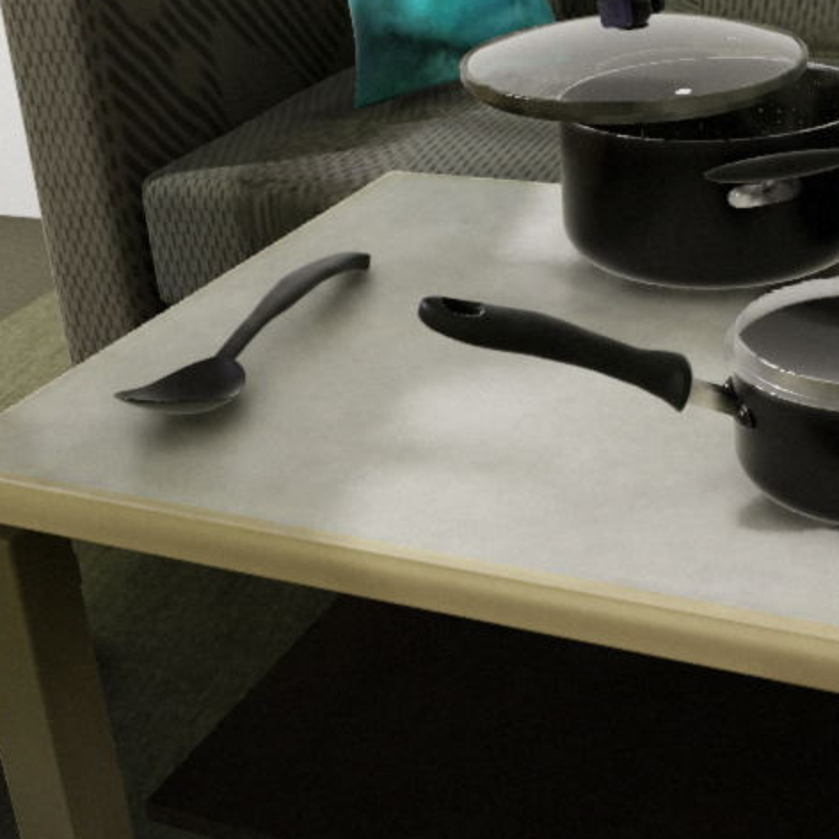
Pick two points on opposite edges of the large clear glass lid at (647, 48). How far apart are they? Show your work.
Physical size ≈ 22.8 cm
Edges: (472, 48), (806, 48)
Size in the image = 806 - 472 = 334 px
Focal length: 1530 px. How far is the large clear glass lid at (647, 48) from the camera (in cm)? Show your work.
Distance from the camera = focal length · physical size / size in the image = 1530 · 22.8 / 334 = 104.4 cm
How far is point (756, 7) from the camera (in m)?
1.775
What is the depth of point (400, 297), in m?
1.064
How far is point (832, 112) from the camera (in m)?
1.146
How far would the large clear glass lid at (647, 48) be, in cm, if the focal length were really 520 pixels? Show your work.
Distance from the camera = focal length · physical size / size in the image = 520 · 22.8 / 334 = 35.5 cm
